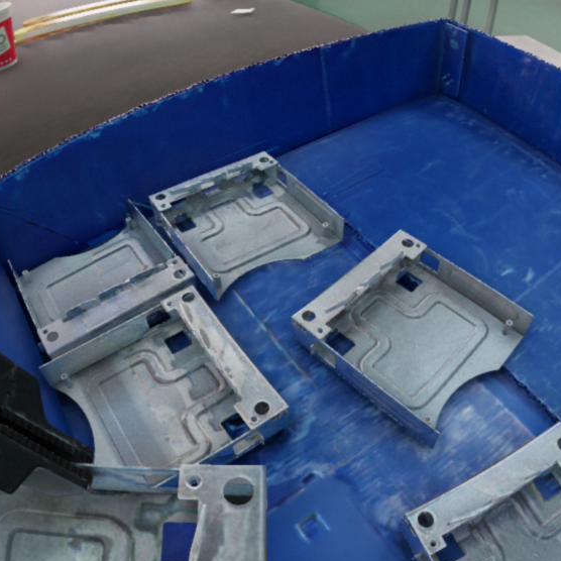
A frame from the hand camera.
### In this photo, does the silver metal accessory at x=295, y=225 lie less than 51 centimeters from the point the shot was taken from? Answer yes or no.
Yes

### How far into the scene is the spot at pixel x=549, y=380, counting from the camera (cm)? Round it. Tell me briefly.
29 centimeters.

### The spot at pixel x=327, y=354 and the spot at pixel x=315, y=506: which one is nearer to the camera? Tell me briefly.
The spot at pixel x=315, y=506 sits closer.

